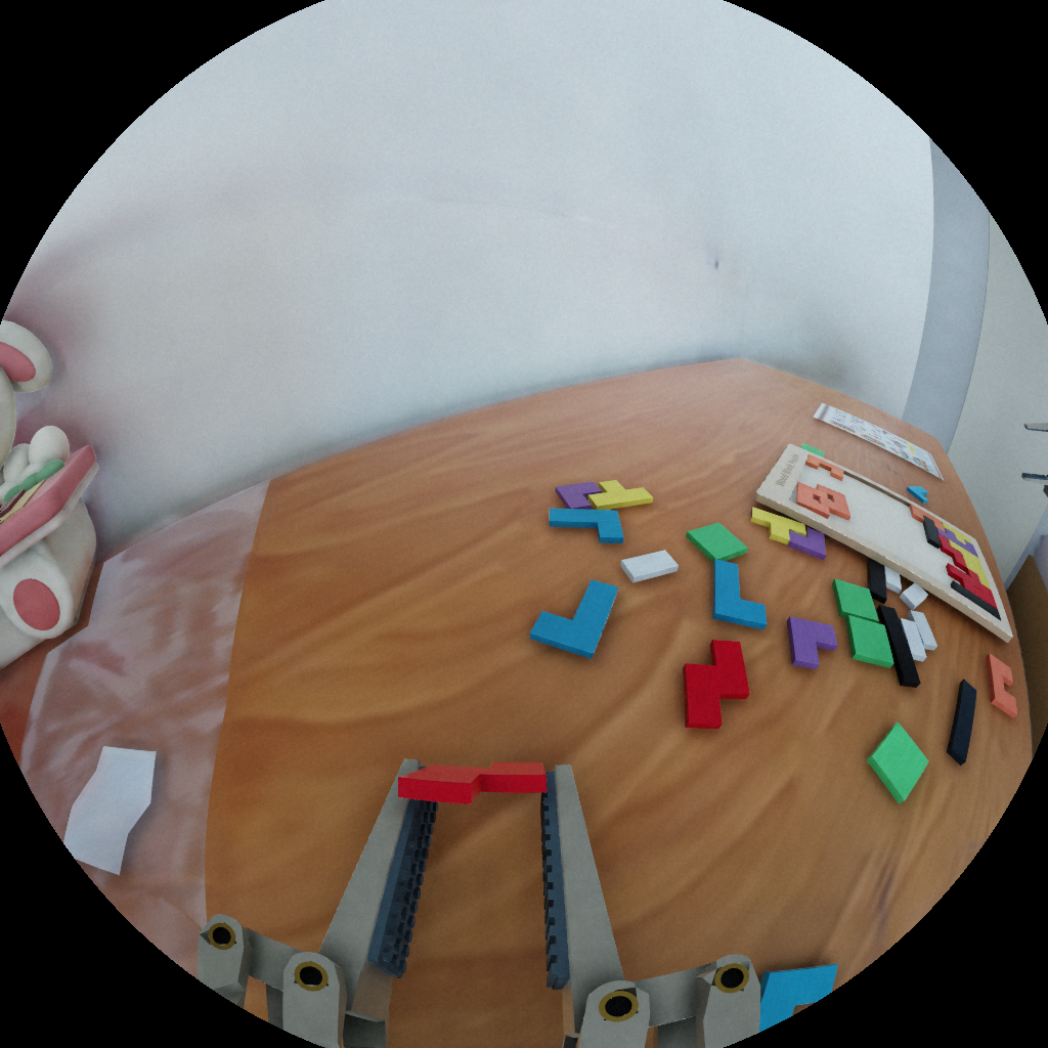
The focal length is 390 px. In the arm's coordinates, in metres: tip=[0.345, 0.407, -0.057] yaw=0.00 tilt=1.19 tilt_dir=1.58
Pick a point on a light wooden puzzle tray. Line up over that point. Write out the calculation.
Light wooden puzzle tray: pixel (878, 523)
Where the gripper would land: (495, 817)
Error right in the picture ≈ 0.316 m
Error up in the picture ≈ 0.165 m
Picture right, in the arm's axes = (cos(yaw), sin(yaw)) = (cos(0.00), sin(0.00)) = (1.000, 0.000)
Picture up, in the arm's axes = (-sin(yaw), cos(yaw)) = (0.000, 1.000)
Move = error right × picture right + error up × picture up = 0.316 × (1.000, 0.000) + 0.165 × (0.000, 1.000) = (0.316, 0.165) m
New position = tip + move = (0.345, 0.407) + (0.316, 0.165) = (0.661, 0.572) m
Length of the move = √(0.316² + 0.165²) = 0.356 m
Lined up to begin with (within 0.02 m)? 0.356 ≥ 0.02, so no
